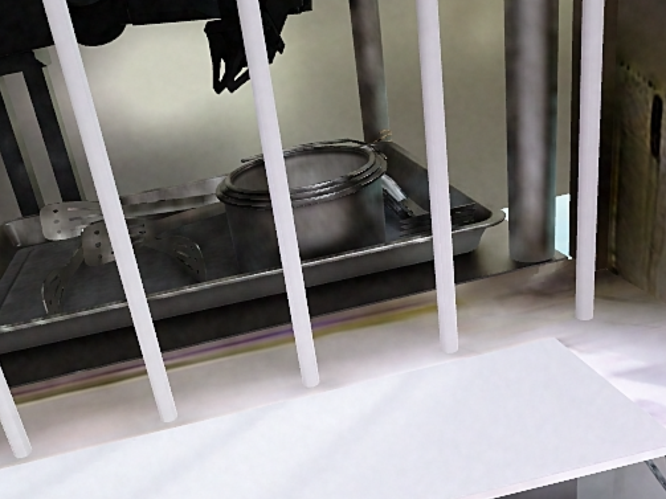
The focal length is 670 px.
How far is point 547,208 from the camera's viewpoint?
2.121 feet

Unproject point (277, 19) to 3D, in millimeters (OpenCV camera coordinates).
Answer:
(-81, -321, 958)

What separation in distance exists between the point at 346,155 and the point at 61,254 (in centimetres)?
40.7

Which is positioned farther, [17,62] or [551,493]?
[17,62]

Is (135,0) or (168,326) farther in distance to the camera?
(135,0)

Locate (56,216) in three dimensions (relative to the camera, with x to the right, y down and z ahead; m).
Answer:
(-0.358, -0.044, 0.832)

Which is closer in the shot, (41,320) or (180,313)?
(41,320)

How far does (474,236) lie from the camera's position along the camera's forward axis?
0.687 metres

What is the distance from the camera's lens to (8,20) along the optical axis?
115.9cm

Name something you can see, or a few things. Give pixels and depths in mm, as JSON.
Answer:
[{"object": "steel pan", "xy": [340, 166], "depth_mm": 774}]

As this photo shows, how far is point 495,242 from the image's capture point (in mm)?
720

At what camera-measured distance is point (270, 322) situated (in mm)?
618

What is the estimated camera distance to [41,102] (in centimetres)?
133.6

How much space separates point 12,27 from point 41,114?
0.711 feet

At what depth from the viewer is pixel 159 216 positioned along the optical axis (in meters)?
0.961

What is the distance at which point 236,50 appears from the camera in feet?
2.961

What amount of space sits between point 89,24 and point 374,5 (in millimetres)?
542

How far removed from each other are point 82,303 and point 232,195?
0.689 ft
